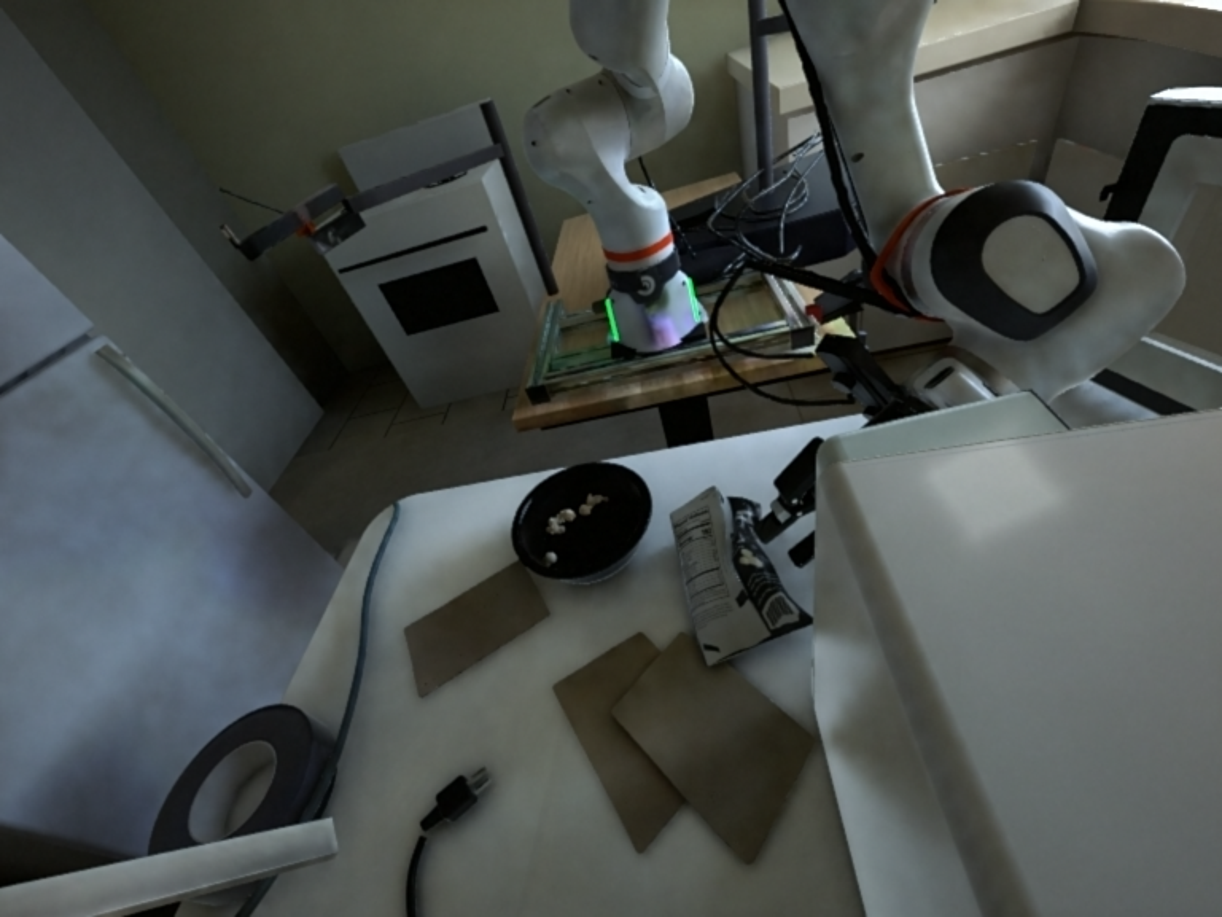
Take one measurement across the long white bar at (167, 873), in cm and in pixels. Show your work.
Actual span ≈ 2.8 cm
Edge pixels: (163, 853), (173, 902)
Span in pixels = sqrt((173 - 163)^2 + (902 - 853)^2) = 50 px
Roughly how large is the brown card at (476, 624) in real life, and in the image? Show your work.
Actual span ≈ 16.4 cm
Edge pixels: (412, 663), (537, 588)
Span in pixels = sqrt((537 - 412)^2 + (663 - 588)^2) = 146 px
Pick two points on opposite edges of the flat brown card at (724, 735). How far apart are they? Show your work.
Actual span ≈ 11.1 cm
Edge pixels: (678, 790), (763, 692)
Span in pixels = sqrt((763 - 678)^2 + (790 - 692)^2) = 130 px
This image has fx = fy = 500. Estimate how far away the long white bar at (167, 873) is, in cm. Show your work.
Distance = focal length * actual span / span in pixels = 500 * 2.8 / 50 = 28.0 cm
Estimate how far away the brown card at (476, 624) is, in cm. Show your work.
Distance = focal length * actual span / span in pixels = 500 * 16.4 / 146 = 56.2 cm
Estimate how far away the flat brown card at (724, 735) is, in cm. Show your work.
Distance = focal length * actual span / span in pixels = 500 * 11.1 / 130 = 42.7 cm
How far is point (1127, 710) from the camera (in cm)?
14.3
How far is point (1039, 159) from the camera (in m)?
1.45
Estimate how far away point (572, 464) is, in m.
1.96
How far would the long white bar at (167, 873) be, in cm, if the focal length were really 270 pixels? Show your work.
Distance = focal length * actual span / span in pixels = 270 * 2.8 / 50 = 15.1 cm
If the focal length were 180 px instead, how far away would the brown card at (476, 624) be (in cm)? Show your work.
Distance = focal length * actual span / span in pixels = 180 * 16.4 / 146 = 20.2 cm
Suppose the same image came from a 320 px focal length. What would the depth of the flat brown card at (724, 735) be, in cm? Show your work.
Distance = focal length * actual span / span in pixels = 320 * 11.1 / 130 = 27.3 cm
